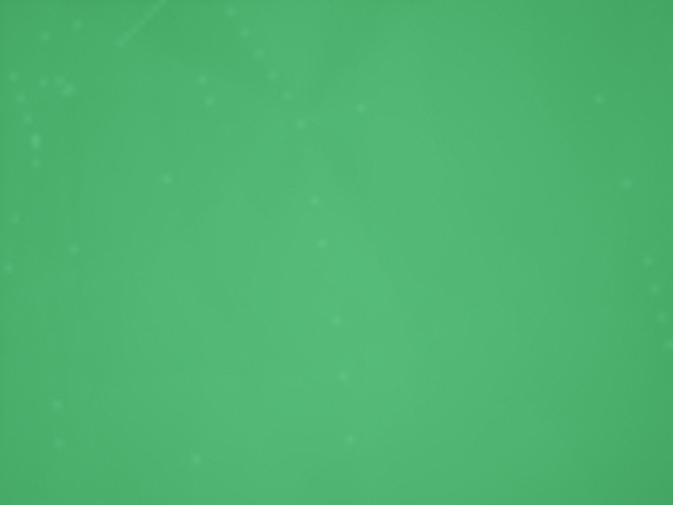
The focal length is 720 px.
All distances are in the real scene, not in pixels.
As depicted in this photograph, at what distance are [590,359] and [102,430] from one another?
2.3 cm

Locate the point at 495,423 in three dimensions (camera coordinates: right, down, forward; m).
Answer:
(0.007, 0.008, 0.034)

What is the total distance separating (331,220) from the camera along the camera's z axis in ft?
0.113

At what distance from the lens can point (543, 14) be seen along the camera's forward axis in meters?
0.034

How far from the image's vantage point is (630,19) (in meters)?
0.033

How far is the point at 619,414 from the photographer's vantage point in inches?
1.30

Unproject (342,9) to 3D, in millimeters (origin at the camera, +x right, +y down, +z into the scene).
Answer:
(0, -12, 35)

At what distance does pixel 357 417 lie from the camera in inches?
1.34

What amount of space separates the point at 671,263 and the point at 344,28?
0.062ft

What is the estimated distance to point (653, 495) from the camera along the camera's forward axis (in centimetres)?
3.3

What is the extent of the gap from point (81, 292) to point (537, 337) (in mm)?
21

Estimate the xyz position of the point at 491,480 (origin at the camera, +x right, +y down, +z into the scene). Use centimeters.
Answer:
(0.7, 1.1, 3.4)

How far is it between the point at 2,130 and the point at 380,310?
0.76 inches

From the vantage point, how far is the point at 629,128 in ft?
0.108

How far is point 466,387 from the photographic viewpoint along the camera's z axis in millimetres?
34

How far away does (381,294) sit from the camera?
0.112ft
